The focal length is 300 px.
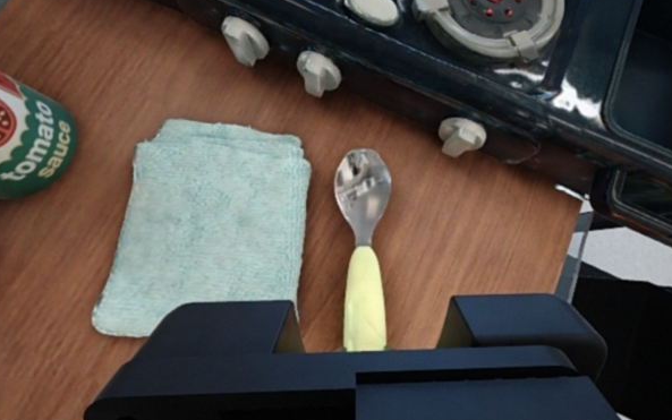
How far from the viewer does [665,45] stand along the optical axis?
0.576 feet

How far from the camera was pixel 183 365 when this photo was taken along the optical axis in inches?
1.58

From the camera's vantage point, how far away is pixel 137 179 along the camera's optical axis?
0.598ft

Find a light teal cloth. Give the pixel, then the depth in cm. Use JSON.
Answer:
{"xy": [226, 190], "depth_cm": 17.8}

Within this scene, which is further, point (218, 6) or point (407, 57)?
point (218, 6)

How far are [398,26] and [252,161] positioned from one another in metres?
0.11

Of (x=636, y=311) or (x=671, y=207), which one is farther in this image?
(x=636, y=311)

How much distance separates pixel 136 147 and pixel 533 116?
0.22m

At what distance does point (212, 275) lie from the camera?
0.17m

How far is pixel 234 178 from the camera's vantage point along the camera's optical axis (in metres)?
0.18

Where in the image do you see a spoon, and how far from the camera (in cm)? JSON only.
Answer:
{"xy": [359, 205], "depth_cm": 16.8}

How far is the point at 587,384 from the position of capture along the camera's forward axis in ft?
0.11

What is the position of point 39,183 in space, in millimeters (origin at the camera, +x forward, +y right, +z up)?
(190, -164, 15)

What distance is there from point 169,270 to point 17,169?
9.2 cm

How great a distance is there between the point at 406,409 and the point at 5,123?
0.709 ft

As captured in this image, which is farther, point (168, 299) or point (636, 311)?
point (636, 311)

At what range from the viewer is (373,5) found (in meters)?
0.15

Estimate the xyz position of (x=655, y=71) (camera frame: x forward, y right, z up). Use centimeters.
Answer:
(17.3, 21.2, 9.2)

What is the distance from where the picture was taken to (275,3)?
16.0 cm
